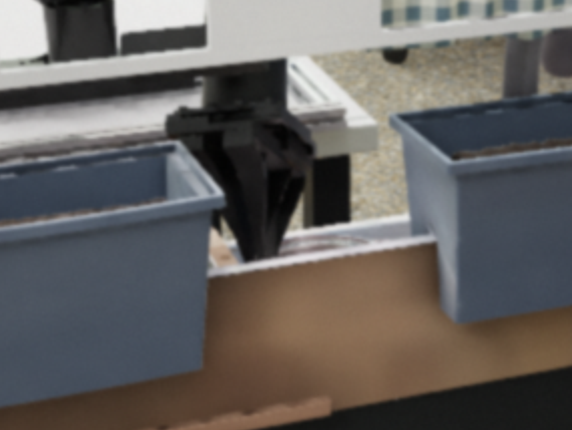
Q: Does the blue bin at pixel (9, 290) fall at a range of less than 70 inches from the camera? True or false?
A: True
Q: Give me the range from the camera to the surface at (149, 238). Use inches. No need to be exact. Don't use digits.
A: Thirty-six inches
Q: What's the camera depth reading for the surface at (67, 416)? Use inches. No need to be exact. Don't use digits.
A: Thirty-nine inches
